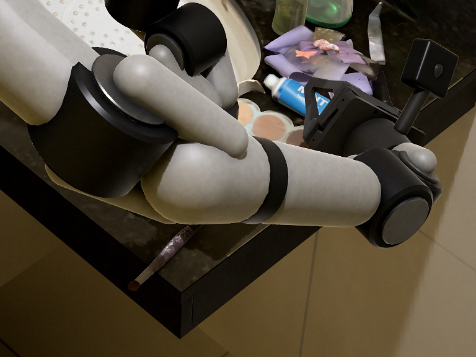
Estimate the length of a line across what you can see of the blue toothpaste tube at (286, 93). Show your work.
Actual size ≈ 2.8 cm
Edges: (281, 104), (294, 80)
Size in the image = √((294 - 281)² + (104 - 80)²) = 27 px
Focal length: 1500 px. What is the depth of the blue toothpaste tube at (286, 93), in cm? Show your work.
Depth = focal length · actual size / size in the image = 1500 · 2.8 / 27 = 155.6 cm
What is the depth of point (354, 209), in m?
1.141
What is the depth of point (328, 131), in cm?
132.6
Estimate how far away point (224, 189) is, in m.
1.020
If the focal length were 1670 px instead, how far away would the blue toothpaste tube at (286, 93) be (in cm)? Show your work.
Depth = focal length · actual size / size in the image = 1670 · 2.8 / 27 = 173.2 cm
